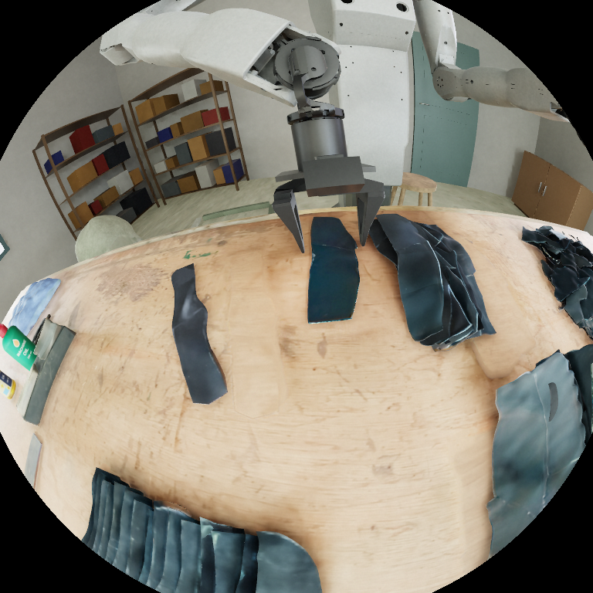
Query: how far away is the spot at (173, 305) from the camera in this shot
Measure in inches.
Result: 9.8
Query: Quick one: the spot at (509, 373) or the narrow black strip at (185, 311), which is farther out from the camera?
Result: narrow black strip at (185, 311)
Query: What depth does the camera see the blue cloth at (45, 286) at (inches)?
Result: 13.0
Query: Check if the spot at (218, 248) is closer to camera than the spot at (306, 520). Write 1 for yes and 0 for no.
Result: 0
